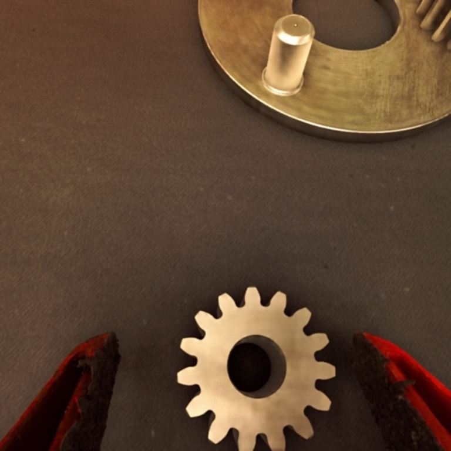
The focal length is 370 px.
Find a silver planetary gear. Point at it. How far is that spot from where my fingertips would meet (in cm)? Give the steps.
Where the fingertips would meet: pixel (239, 354), depth ≈ 10.0 cm
Silver planetary gear: pixel (296, 389), depth ≈ 9.6 cm
Ahead = object depth − fingertip depth = 9.6 − 10.0 = -0.4 cm
Right of the fingertips ≈ 1.5 cm
Down from the fingertips ≈ 0.8 cm
Distance = √(ahead² + right² + down²) = √((-0.4)² + 1.5² + 0.8²) = 1.7 cm
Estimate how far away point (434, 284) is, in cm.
13.4
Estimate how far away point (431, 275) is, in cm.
13.5
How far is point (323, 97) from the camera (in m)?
0.153
